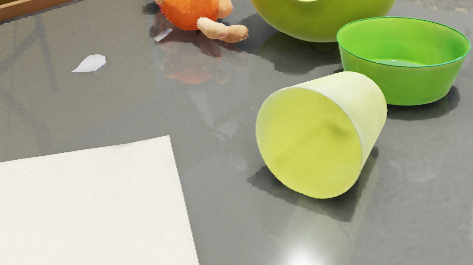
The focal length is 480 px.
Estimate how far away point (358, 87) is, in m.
0.331
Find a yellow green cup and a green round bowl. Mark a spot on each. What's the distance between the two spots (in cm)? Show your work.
Yellow green cup: pixel (320, 145), depth ≈ 37.2 cm
Green round bowl: pixel (423, 64), depth ≈ 48.9 cm
Offset in the image plane ≈ 14.0 cm
Depth offset = 48.9 - 37.2 = 11.7 cm
Total distance = √(offset in the image plane² + depth offset²) = √(14.0² + 11.7²) = 18.2 cm
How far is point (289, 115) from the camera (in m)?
0.361
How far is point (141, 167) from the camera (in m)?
0.356
